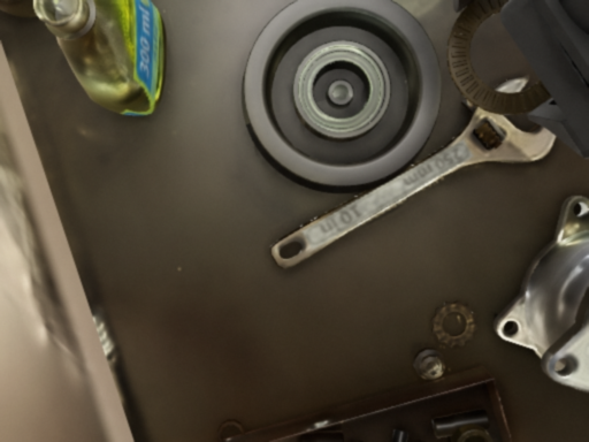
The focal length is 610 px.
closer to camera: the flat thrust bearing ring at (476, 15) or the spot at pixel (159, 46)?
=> the flat thrust bearing ring at (476, 15)
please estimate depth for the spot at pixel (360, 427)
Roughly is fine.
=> 47 cm
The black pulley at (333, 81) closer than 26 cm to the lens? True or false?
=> false
